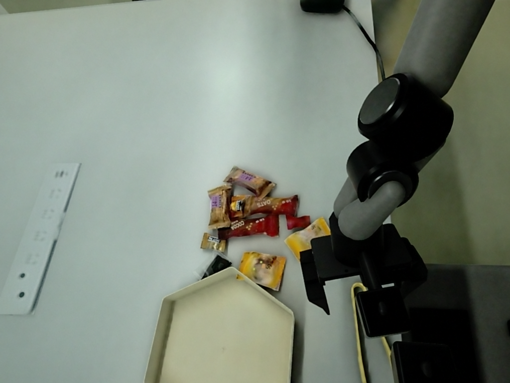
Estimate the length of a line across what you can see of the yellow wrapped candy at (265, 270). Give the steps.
Actual span ≈ 6.6 cm
Edge pixels: (240, 264), (281, 274)
Span in the image = √((281 − 240)² + (274 − 264)²) = 42 px
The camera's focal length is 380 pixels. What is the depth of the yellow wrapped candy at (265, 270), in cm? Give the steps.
Depth = focal length × actual span / span in the image = 380 × 6.6 / 42 = 59.7 cm
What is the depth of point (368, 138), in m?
0.338
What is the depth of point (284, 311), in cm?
55.5
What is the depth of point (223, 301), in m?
0.577
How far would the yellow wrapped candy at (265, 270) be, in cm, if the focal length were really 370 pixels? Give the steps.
Depth = focal length × actual span / span in the image = 370 × 6.6 / 42 = 58.1 cm
